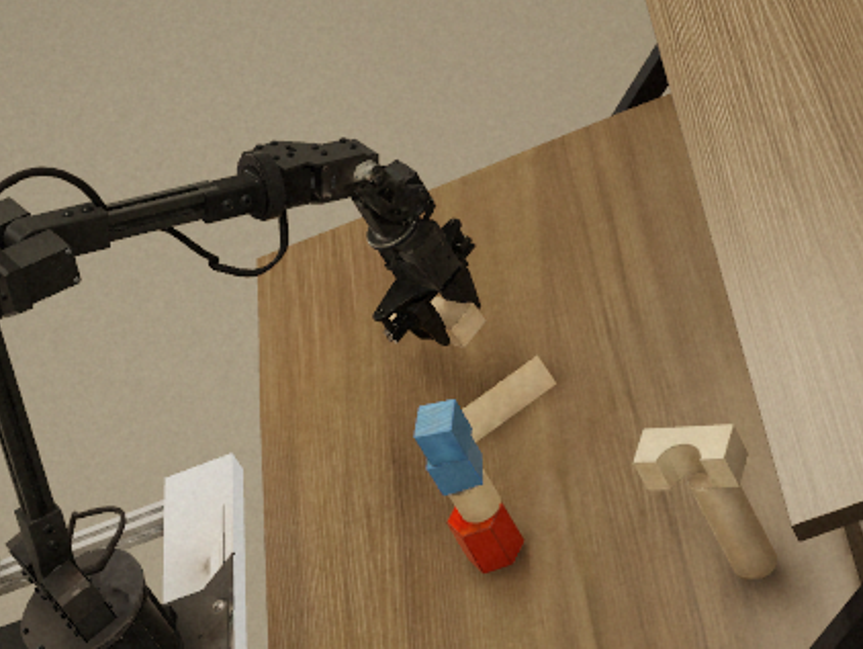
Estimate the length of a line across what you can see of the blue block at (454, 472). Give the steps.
Physical size: about 3.9 cm
Endpoints: (435, 483), (482, 457)
Apparent size = sqrt((482 - 435)^2 + (483 - 457)^2) = 54 px
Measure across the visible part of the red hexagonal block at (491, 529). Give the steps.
Physical size: about 4.0 cm
Endpoints: (461, 548), (511, 518)
Apparent size = sqrt((511 - 461)^2 + (548 - 518)^2) = 58 px
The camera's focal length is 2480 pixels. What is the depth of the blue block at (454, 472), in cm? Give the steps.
Distance from the camera = focal length * physical size / apparent size = 2480 * 3.9 / 54 = 179.1 cm
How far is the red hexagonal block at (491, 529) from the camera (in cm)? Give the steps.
Distance from the camera = focal length * physical size / apparent size = 2480 * 4.0 / 58 = 171.0 cm
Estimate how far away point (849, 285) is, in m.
1.576
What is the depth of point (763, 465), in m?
1.683
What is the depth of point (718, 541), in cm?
160.3
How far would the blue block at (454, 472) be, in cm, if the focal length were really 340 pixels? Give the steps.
Distance from the camera = focal length * physical size / apparent size = 340 * 3.9 / 54 = 24.6 cm
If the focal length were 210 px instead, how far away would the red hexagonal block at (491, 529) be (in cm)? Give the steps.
Distance from the camera = focal length * physical size / apparent size = 210 * 4.0 / 58 = 14.5 cm
